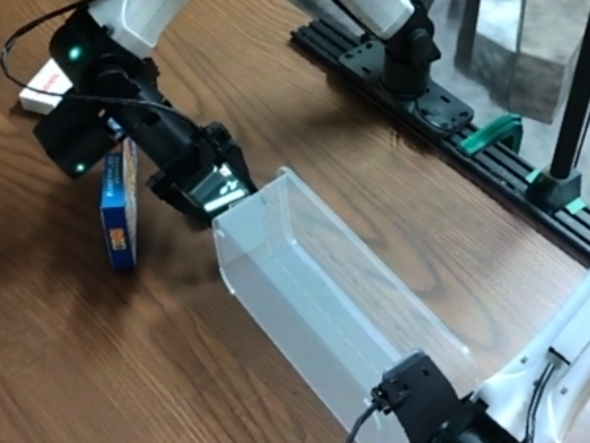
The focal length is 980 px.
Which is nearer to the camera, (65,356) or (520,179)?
(65,356)

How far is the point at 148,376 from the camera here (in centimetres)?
102.6

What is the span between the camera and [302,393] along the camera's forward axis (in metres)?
1.010

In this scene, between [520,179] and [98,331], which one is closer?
[98,331]

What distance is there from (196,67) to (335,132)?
0.755 ft

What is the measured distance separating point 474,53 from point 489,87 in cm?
9.8

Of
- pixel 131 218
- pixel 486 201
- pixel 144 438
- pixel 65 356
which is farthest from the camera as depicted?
pixel 486 201

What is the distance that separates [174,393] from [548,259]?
0.453m

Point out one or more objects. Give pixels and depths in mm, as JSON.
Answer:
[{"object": "box", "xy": [116, 172], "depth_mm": 1080}]

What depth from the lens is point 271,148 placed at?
1255 mm

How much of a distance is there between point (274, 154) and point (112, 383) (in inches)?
14.61

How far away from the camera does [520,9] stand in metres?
2.445

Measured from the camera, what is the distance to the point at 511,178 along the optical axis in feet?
3.909

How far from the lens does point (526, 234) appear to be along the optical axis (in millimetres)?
1156

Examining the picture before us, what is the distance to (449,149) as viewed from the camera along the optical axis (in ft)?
4.032

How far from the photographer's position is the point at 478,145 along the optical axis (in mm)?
1217

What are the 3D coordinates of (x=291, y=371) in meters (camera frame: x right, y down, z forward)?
(-0.003, 0.155, 1.029)

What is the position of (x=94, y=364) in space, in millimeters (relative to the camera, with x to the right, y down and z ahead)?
(-206, 147, 1036)
